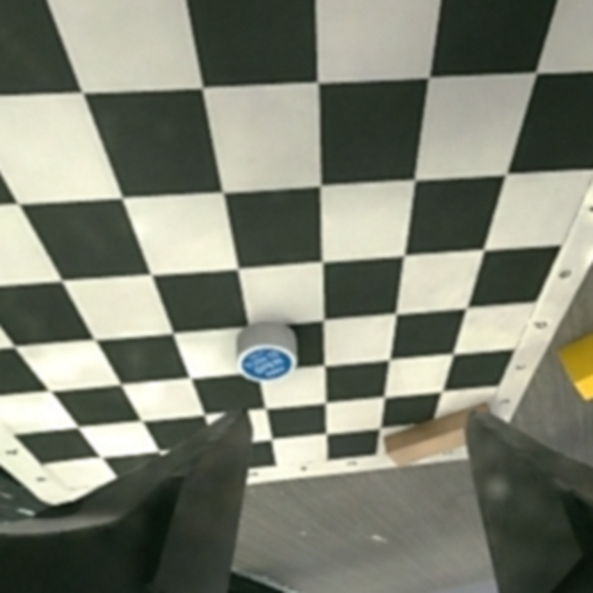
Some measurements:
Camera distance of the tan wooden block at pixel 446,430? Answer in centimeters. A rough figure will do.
Somewhere near 31cm.

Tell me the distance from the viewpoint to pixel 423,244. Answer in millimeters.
Its depth is about 221mm.

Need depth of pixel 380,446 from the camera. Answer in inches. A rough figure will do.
Close to 14in.

